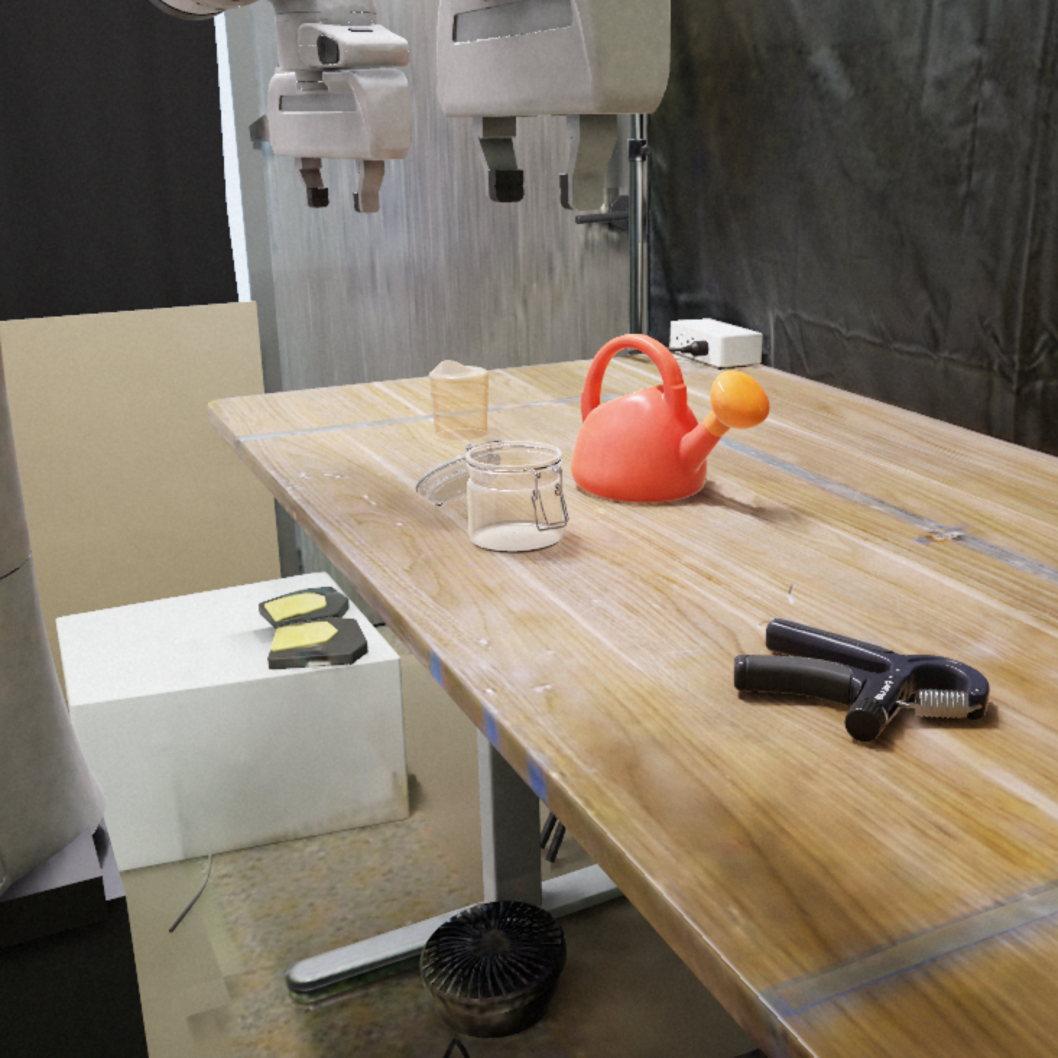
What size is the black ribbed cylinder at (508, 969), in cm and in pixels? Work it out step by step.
Physical span ≈ 20.1 cm
Edges: (420, 969), (563, 969)
Apparent span = 563 - 420 = 143 px
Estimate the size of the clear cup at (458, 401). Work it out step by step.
Physical span ≈ 8.8 cm
Edges: (458, 363), (458, 441)
Apparent span = 441 - 363 = 78 px
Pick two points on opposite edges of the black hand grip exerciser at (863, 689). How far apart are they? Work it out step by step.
Physical span ≈ 15.2 cm
Edges: (734, 659), (982, 718)
Apparent span = √((982 - 734)² + (718 - 659)²) = 255 px
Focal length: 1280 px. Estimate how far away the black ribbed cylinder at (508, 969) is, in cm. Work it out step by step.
Depth = focal length · physical span / apparent span = 1280 · 20.1 / 143 = 179.9 cm
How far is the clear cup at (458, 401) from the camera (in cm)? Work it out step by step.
Depth = focal length · physical span / apparent span = 1280 · 8.8 / 78 = 144.4 cm
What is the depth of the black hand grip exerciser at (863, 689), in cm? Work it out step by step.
Depth = focal length · physical span / apparent span = 1280 · 15.2 / 255 = 76.3 cm
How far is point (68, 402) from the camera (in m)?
2.582
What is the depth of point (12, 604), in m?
0.584
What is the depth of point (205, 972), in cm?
189.1
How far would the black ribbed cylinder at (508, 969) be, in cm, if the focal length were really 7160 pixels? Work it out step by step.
Depth = focal length · physical span / apparent span = 7160 · 20.1 / 143 = 1006.4 cm
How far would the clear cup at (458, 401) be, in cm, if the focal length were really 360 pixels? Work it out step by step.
Depth = focal length · physical span / apparent span = 360 · 8.8 / 78 = 40.6 cm
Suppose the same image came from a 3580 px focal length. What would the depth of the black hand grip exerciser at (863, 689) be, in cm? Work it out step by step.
Depth = focal length · physical span / apparent span = 3580 · 15.2 / 255 = 213.4 cm
